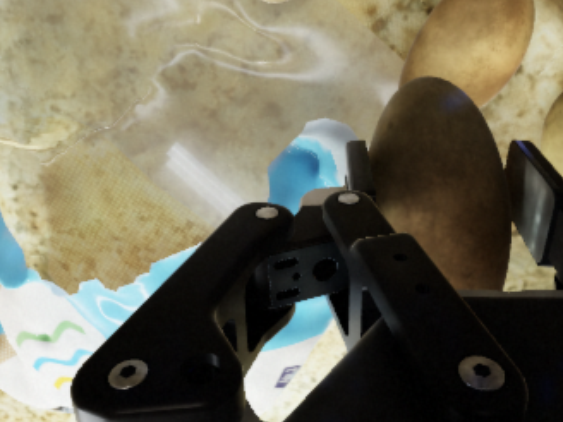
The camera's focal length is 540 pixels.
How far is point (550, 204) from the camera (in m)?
0.13
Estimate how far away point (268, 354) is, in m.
0.30
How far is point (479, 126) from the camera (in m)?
0.15
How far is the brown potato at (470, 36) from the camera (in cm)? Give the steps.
Real span ≈ 5.1 cm
Endpoints: (428, 15), (521, 62)
Span in the image = √((521 - 428)² + (62 - 15)²) = 104 px
Distance = focal length × real span / span in the image = 540 × 5.1 / 104 = 26.5 cm
